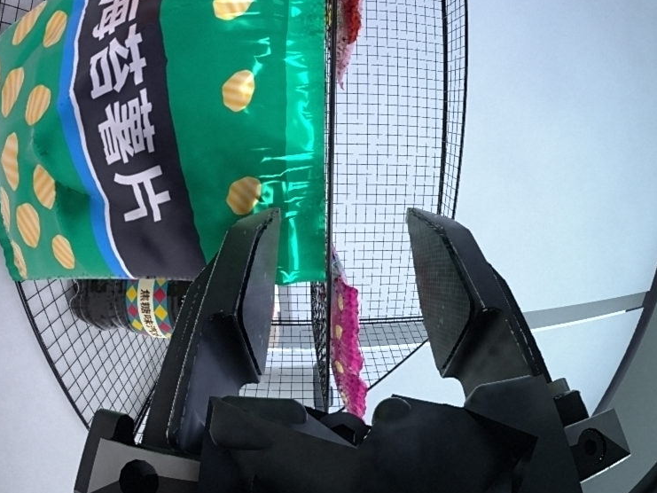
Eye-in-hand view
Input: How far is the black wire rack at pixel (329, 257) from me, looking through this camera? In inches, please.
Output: 8.6 in.
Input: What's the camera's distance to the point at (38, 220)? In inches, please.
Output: 3.8 in.
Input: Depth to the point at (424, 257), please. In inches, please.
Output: 3.4 in.
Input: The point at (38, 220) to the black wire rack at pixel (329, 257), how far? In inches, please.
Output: 6.9 in.
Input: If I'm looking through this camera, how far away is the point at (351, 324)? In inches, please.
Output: 8.7 in.
